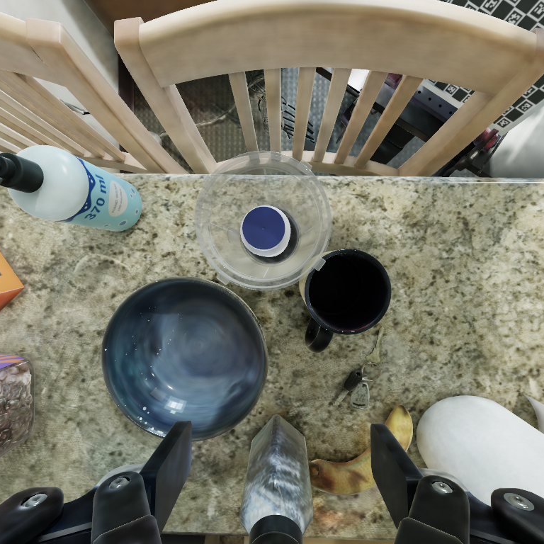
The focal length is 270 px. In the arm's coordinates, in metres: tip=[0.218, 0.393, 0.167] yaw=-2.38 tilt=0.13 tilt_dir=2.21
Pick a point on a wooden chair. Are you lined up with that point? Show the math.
Wooden chair: pixel (488, 59)
Spot straight below the gripper: (282, 321)
Error right in the picture: about 0.223 m
Error up in the picture: about 0.297 m
Picture right, in the arm's axes = (cos(yaw), sin(yaw)) = (cos(-2.38), sin(-2.38)) = (-0.724, -0.690)
Picture up, in the arm's axes = (-sin(yaw), cos(yaw)) = (0.690, -0.724)
Move = error right * picture right + error up * picture up = 0.223 * (-0.724, -0.690) + 0.297 * (0.690, -0.724) = (0.043, -0.369) m
Target = tip + move = (0.218, 0.393) + (0.043, -0.369) = (0.261, 0.024) m
Distance to move = sqrt(0.043^2 + (-0.369)^2) = 0.371 m
Lined up (within 0.02 m)? 0.371 >= 0.02, so no
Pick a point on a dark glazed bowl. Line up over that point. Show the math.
Dark glazed bowl: pixel (166, 349)
Spot straight below the gripper: (282, 321)
Error right in the picture: about -0.151 m
Error up in the picture: about -0.034 m
Picture right, in the arm's axes = (cos(yaw), sin(yaw)) = (cos(-2.38), sin(-2.38)) = (-0.724, -0.690)
Picture up, in the arm's axes = (-sin(yaw), cos(yaw)) = (0.690, -0.724)
Move = error right * picture right + error up * picture up = -0.151 * (-0.724, -0.690) + (-0.034) * (0.690, -0.724) = (0.086, 0.129) m
Target = tip + move = (0.218, 0.393) + (0.086, 0.129) = (0.304, 0.522) m
Distance to move = sqrt(0.086^2 + 0.129^2) = 0.155 m
Lined up before moving (within 0.02 m)? 0.155 >= 0.02, so no
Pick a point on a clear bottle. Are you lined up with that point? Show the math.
Clear bottle: pixel (271, 484)
Spot straight below the gripper: (282, 321)
Error right in the picture: about -0.010 m
Error up in the picture: about -0.128 m
Picture right, in the arm's axes = (cos(yaw), sin(yaw)) = (cos(-2.38), sin(-2.38)) = (-0.724, -0.690)
Picture up, in the arm's axes = (-sin(yaw), cos(yaw)) = (0.690, -0.724)
Move = error right * picture right + error up * picture up = -0.010 * (-0.724, -0.690) + (-0.128) * (0.690, -0.724) = (-0.081, 0.100) m
Target = tip + move = (0.218, 0.393) + (-0.081, 0.100) = (0.137, 0.493) m
Distance to move = sqrt((-0.081)^2 + 0.100^2) = 0.129 m
Lined up (within 0.02 m)? 0.129 >= 0.02, so no
